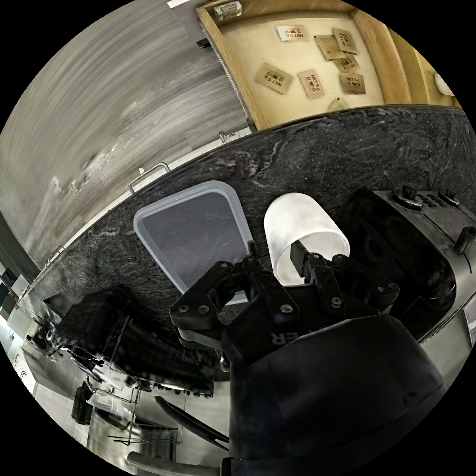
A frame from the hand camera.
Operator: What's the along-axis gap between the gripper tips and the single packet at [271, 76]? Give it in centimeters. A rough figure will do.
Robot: 16 cm
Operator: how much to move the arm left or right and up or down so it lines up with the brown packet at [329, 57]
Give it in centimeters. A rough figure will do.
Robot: 14 cm right, 33 cm up
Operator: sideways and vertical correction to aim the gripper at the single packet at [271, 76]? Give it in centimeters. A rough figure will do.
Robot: 3 cm right, 26 cm up
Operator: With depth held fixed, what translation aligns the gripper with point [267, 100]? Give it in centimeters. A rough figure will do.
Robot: 2 cm right, 21 cm up
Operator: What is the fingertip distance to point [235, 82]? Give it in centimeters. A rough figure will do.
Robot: 27 cm
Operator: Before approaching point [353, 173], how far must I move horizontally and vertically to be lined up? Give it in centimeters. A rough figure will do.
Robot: 12 cm right, 8 cm up
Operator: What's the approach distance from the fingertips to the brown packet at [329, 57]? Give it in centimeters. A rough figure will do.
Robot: 14 cm
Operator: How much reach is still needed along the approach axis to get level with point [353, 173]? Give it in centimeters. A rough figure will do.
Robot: 5 cm
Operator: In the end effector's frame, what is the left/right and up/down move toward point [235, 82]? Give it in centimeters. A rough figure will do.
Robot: 4 cm left, 23 cm up
